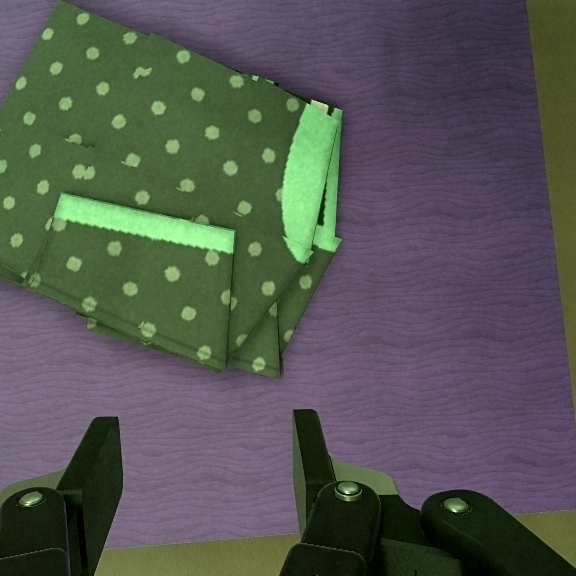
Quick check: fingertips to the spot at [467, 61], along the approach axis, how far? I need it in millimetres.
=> 285
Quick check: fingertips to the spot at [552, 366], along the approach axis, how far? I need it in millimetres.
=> 227
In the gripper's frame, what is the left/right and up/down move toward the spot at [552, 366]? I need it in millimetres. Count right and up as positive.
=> (205, -64)
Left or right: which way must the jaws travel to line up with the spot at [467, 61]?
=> right
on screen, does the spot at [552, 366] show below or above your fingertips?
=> above
